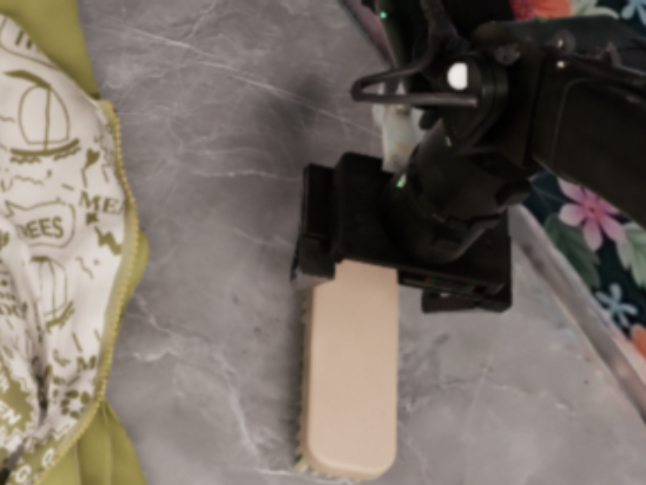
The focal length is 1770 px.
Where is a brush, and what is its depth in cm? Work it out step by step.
Position in the image: (339, 315)
Endpoints: (303, 370), (396, 372)
Size in the image = √((396 − 303)² + (372 − 370)²) = 93 px
Real size ≈ 5.7 cm
Distance = focal length × real size ÷ size in the image = 1770 × 5.7 ÷ 93 = 108.5 cm
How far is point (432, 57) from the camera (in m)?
0.865
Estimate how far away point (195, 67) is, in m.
1.135
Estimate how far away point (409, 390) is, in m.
1.102
